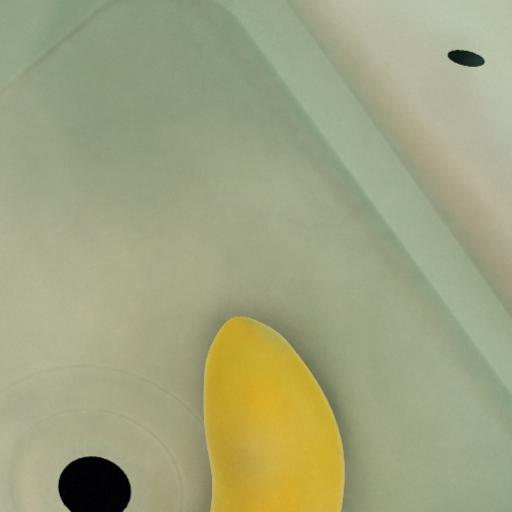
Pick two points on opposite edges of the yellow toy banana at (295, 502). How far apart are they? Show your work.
True size ≈ 2.7 cm
Edge pixels: (212, 495), (341, 507)
Size in the image = √((341 − 212)² + (507 − 495)²) = 130 px
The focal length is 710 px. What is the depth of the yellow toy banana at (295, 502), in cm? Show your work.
Distance from the camera = focal length × true size ÷ size in the image = 710 × 2.7 ÷ 130 = 14.7 cm
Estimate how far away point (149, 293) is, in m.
0.16
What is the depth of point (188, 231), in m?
0.16
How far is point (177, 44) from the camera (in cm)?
15.0
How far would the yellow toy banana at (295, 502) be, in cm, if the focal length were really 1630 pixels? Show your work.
Distance from the camera = focal length × true size ÷ size in the image = 1630 × 2.7 ÷ 130 = 33.9 cm
